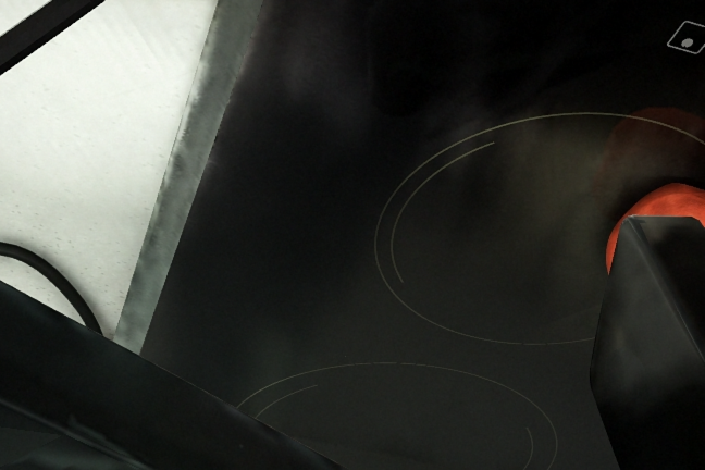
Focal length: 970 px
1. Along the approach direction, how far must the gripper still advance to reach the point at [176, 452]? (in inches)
2.3 in or so.
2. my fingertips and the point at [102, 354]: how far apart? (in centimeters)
That's about 10.1 cm.
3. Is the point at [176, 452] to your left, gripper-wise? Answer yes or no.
Yes
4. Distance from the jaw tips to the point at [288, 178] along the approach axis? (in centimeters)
The point at [288, 178]: 23.4 cm.
